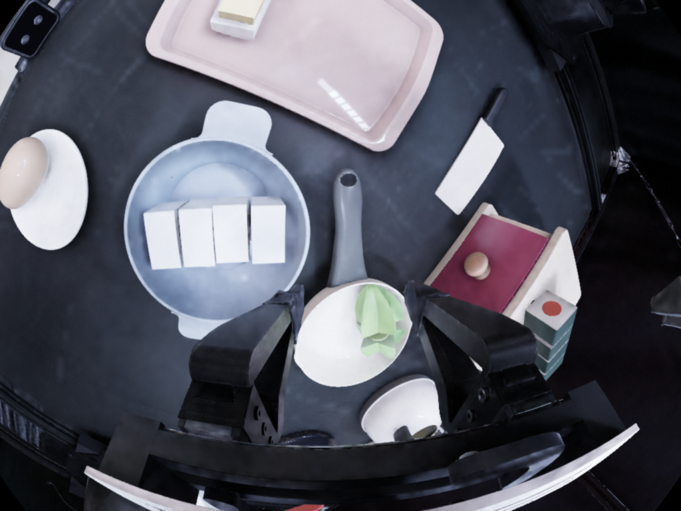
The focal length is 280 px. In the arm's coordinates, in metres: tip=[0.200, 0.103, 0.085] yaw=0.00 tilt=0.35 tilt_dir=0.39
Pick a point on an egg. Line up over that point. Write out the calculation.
Egg: at (39, 170)
Going straight down, the gripper lands at: (310, 234)
Offset right in the picture ~ -0.212 m
Offset up in the picture ~ 0.090 m
Picture right, in the arm's axes = (cos(yaw), sin(yaw)) = (cos(0.00), sin(0.00)) = (1.000, 0.000)
Picture up, in the arm's axes = (-sin(yaw), cos(yaw)) = (0.000, 1.000)
Move = offset right * picture right + offset up * picture up = -0.212 * (1.000, 0.000) + 0.090 * (0.000, 1.000) = (-0.212, 0.090) m
New position = tip + move = (0.200, 0.103) + (-0.212, 0.090) = (-0.012, 0.193) m
Length of the move = sqrt((-0.212)**2 + 0.090**2) = 0.230 m
Lined up before the move (within 0.02 m)? 0.230 >= 0.02, so no
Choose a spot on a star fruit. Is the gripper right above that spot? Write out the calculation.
Star fruit: at (383, 311)
Going straight down, the gripper lands at: (310, 234)
Offset right in the picture ~ 0.053 m
Offset up in the picture ~ -0.065 m
Picture right, in the arm's axes = (cos(yaw), sin(yaw)) = (cos(0.00), sin(0.00)) = (1.000, 0.000)
Picture up, in the arm's axes = (-sin(yaw), cos(yaw)) = (0.000, 1.000)
Move = offset right * picture right + offset up * picture up = 0.053 * (1.000, 0.000) + (-0.065) * (0.000, 1.000) = (0.053, -0.065) m
New position = tip + move = (0.200, 0.103) + (0.053, -0.065) = (0.253, 0.038) m
Length of the move = sqrt(0.053**2 + (-0.065)**2) = 0.084 m
Lined up (within 0.02 m)? 0.084 >= 0.02, so no
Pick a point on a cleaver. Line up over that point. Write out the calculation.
Cleaver: at (464, 171)
Going straight down, the gripper lands at: (310, 234)
Offset right in the picture ~ 0.160 m
Offset up in the picture ~ 0.052 m
Picture right, in the arm's axes = (cos(yaw), sin(yaw)) = (cos(0.00), sin(0.00)) = (1.000, 0.000)
Picture up, in the arm's axes = (-sin(yaw), cos(yaw)) = (0.000, 1.000)
Move = offset right * picture right + offset up * picture up = 0.160 * (1.000, 0.000) + 0.052 * (0.000, 1.000) = (0.160, 0.052) m
New position = tip + move = (0.200, 0.103) + (0.160, 0.052) = (0.360, 0.155) m
Length of the move = sqrt(0.160**2 + 0.052**2) = 0.168 m
Lined up before the move (within 0.02 m)? 0.168 >= 0.02, so no
